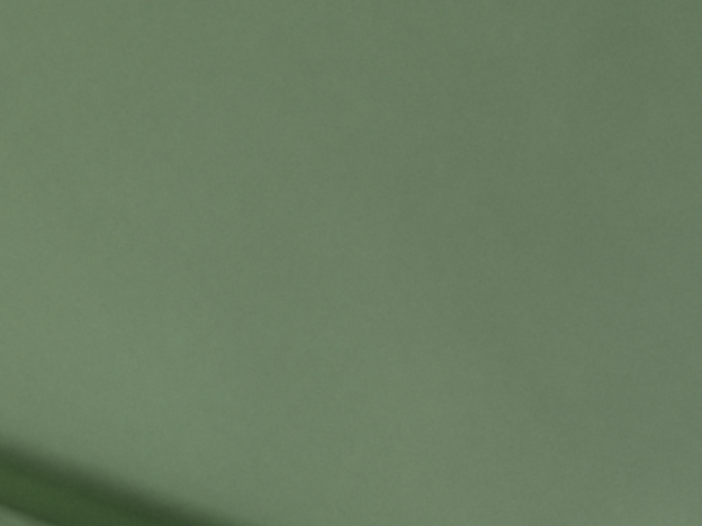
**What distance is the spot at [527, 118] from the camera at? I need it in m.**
0.257 metres

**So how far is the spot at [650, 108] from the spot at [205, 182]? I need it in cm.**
9.6 centimetres

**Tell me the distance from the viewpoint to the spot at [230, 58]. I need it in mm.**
285 millimetres

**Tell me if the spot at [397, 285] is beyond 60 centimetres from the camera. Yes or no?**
no

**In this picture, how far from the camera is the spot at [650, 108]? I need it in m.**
0.245 metres

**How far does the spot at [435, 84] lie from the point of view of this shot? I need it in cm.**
26.4 centimetres

